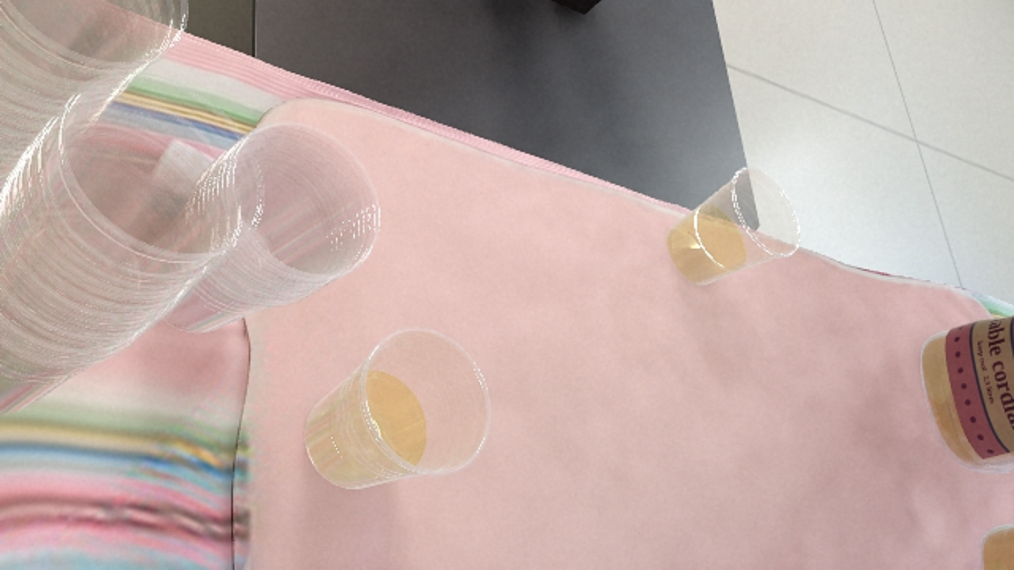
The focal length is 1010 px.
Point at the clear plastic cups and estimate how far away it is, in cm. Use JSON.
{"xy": [325, 181], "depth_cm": 42.9}
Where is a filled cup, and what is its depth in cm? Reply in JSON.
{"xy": [431, 410], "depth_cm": 48.4}
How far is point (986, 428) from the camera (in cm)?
79.0
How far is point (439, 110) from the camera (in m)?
0.902
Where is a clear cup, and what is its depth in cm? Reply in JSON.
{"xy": [758, 212], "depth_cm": 71.1}
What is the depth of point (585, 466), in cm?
58.2
